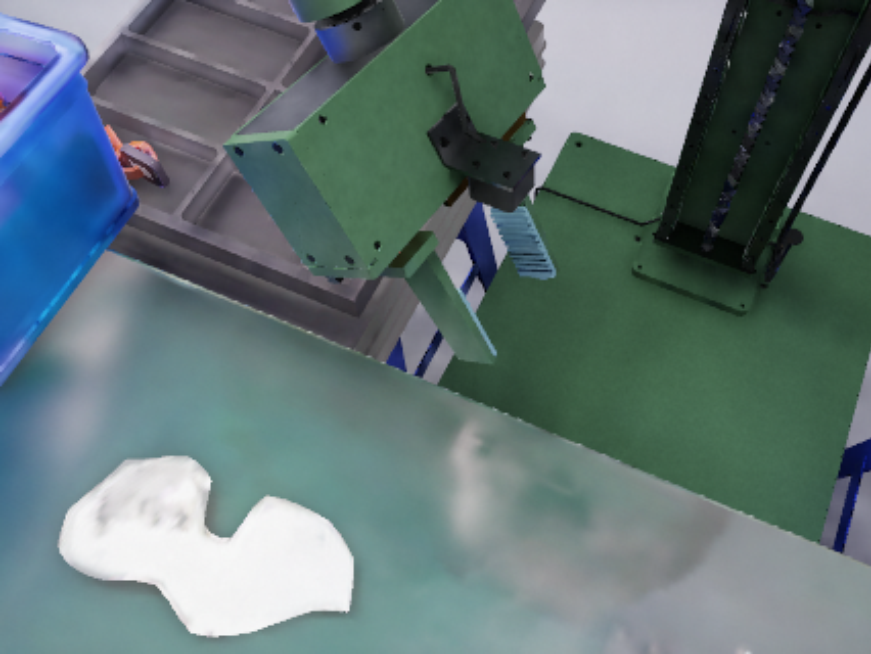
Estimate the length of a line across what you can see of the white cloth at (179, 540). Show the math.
True span: about 17.8 cm
Endpoints: (82, 498), (346, 613)
Span in the image = sqrt((346 - 82)^2 + (613 - 498)^2) = 288 px
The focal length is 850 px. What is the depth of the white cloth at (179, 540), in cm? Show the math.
Depth = focal length * true span / span in the image = 850 * 17.8 / 288 = 52.5 cm
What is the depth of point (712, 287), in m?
1.169
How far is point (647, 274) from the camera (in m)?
1.175
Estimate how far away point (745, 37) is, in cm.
87.4
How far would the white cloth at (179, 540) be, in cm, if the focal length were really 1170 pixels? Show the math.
Depth = focal length * true span / span in the image = 1170 * 17.8 / 288 = 72.3 cm
